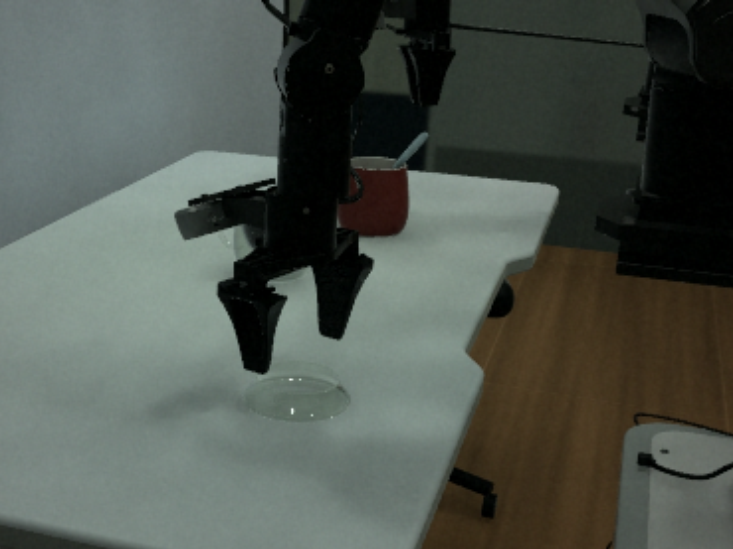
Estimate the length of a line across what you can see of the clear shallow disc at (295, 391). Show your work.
Real size ≈ 8.5 cm
Edges: (243, 391), (346, 391)
Size in the image = 346 − 243 = 103 px
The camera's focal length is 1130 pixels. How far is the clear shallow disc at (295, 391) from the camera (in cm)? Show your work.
Depth = focal length × real size ÷ size in the image = 1130 × 8.5 ÷ 103 = 93.3 cm
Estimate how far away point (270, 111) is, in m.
2.402
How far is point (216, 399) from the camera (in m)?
0.956
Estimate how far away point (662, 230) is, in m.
0.871
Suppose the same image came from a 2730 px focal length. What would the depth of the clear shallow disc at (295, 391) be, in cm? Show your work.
Depth = focal length × real size ÷ size in the image = 2730 × 8.5 ÷ 103 = 225.3 cm
